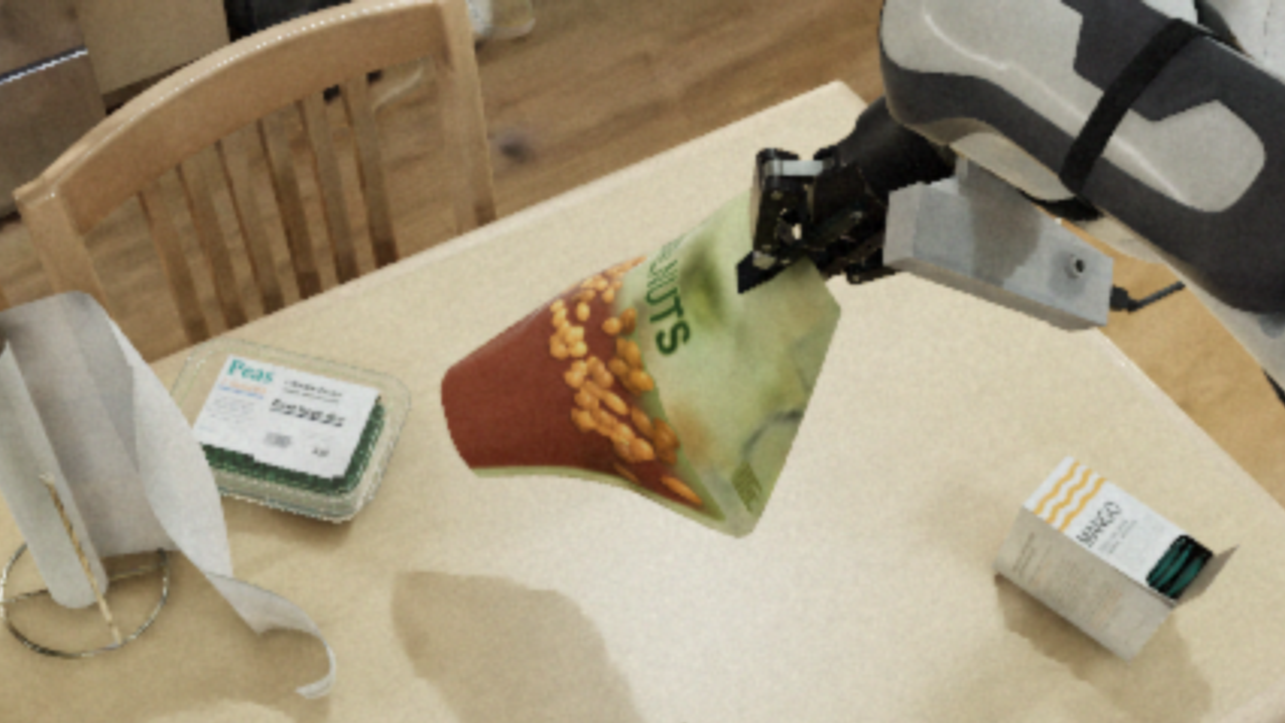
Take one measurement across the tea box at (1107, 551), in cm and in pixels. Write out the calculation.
True span ≈ 13.5 cm
Endpoints: (1031, 498), (1183, 604)
Apparent span = sqrt((1183 - 1031)^2 + (604 - 498)^2) = 185 px
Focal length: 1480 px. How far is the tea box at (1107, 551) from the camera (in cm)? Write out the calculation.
Depth = focal length * true span / apparent span = 1480 * 13.5 / 185 = 108.0 cm
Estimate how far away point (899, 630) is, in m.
1.163
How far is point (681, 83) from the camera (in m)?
2.621
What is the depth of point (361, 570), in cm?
115.8
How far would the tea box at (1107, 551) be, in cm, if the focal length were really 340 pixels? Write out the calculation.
Depth = focal length * true span / apparent span = 340 * 13.5 / 185 = 24.8 cm
